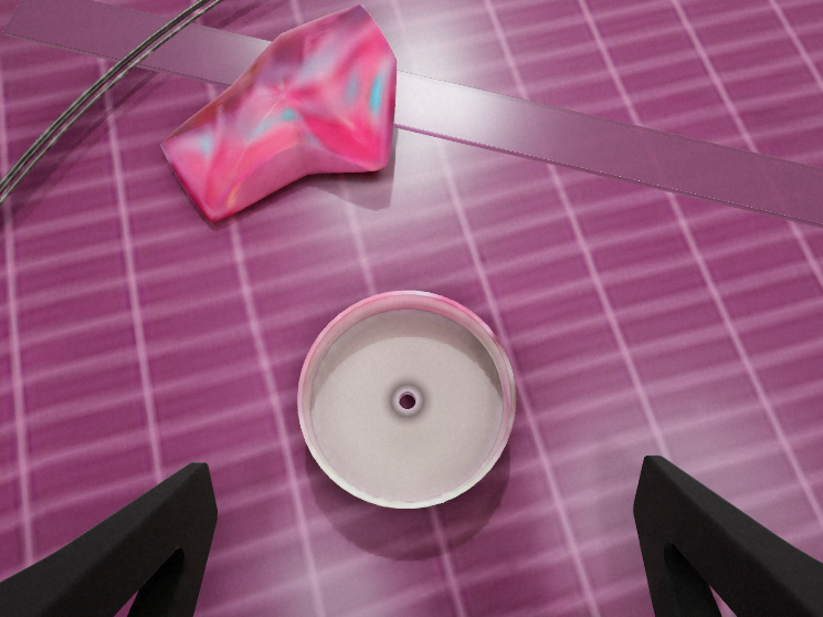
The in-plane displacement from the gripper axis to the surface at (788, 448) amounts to 93 millimetres right and 24 millimetres down.
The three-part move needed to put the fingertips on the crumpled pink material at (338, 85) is 26 millimetres left, 57 millimetres up and 95 millimetres forward.
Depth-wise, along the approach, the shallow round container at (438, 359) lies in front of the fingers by 48 millimetres.
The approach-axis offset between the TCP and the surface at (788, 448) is 38 millimetres.
